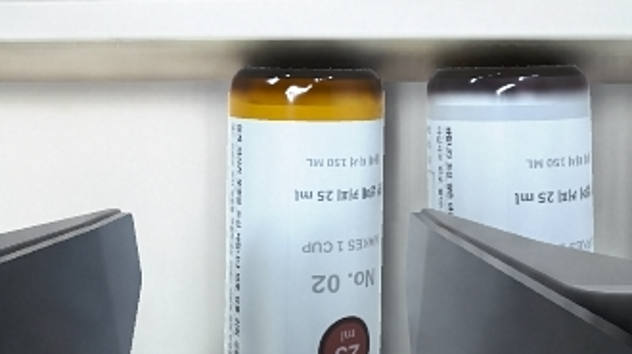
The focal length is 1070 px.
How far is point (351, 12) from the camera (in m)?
0.152
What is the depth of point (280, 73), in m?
0.154
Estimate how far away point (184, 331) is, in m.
0.182
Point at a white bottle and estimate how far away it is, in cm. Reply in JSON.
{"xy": [286, 341], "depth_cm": 15.3}
